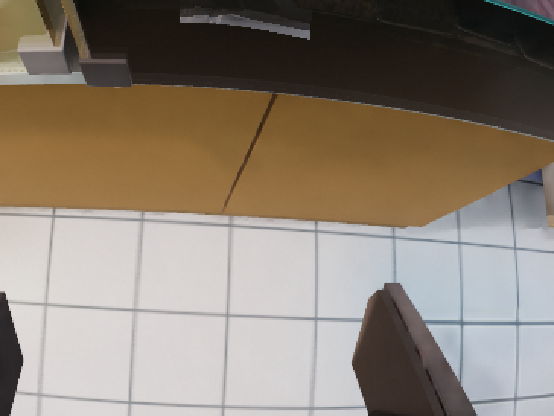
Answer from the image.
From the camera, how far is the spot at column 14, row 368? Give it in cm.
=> around 9 cm
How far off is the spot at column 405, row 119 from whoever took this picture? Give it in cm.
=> around 60 cm
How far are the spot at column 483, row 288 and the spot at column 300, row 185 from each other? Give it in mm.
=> around 700 mm
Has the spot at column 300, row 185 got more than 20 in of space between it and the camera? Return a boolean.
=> true
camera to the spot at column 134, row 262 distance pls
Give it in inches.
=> around 41 in
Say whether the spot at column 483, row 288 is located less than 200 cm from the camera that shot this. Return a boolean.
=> true
